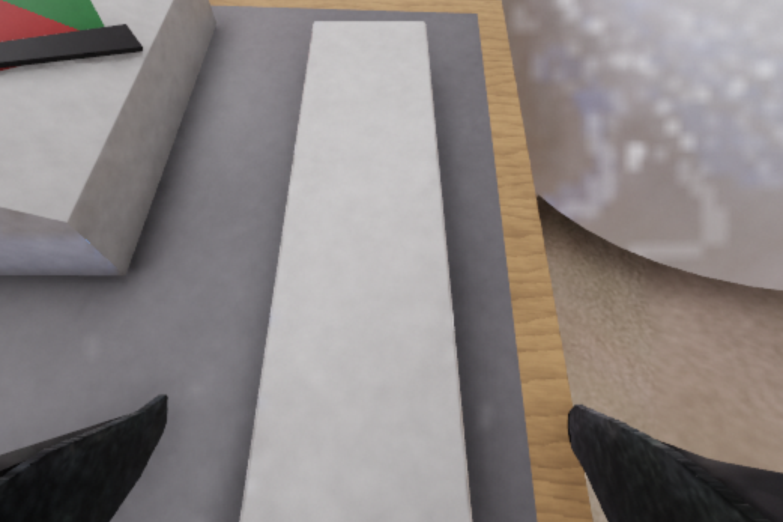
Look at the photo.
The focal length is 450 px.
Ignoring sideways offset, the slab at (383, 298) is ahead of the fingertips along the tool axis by 14mm.
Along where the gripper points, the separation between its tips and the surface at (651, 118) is 158mm.
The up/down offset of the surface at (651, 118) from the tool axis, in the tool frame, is 92mm up.
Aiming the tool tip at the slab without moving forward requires 4mm to the right and 19mm up.
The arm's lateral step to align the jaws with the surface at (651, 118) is 153mm to the right.
